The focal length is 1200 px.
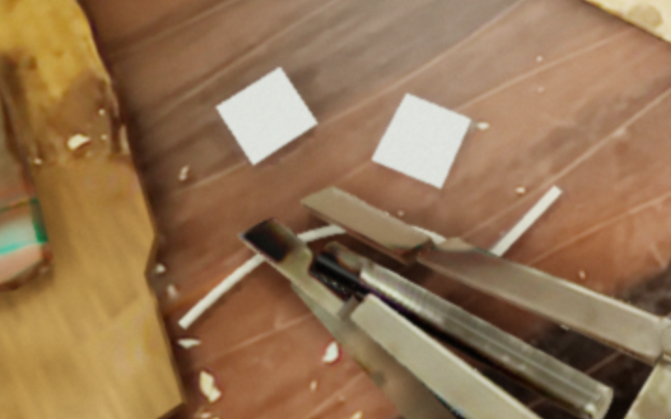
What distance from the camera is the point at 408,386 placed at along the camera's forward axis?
11.41 inches

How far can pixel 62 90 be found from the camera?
0.330 m

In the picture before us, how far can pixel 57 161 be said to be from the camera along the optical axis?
0.324 metres

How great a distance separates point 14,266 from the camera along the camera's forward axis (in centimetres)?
30.8

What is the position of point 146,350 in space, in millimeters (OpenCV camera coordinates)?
(-46, 35, 302)

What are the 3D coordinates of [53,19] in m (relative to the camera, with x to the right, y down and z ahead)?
(-0.075, -0.051, 0.338)

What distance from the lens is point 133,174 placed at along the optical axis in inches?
12.52

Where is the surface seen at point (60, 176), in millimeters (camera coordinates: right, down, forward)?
(-70, -8, 322)

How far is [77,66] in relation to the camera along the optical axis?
13.07 inches

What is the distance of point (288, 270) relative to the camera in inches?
11.72

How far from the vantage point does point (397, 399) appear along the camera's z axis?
0.949 ft

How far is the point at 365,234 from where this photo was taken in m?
0.296
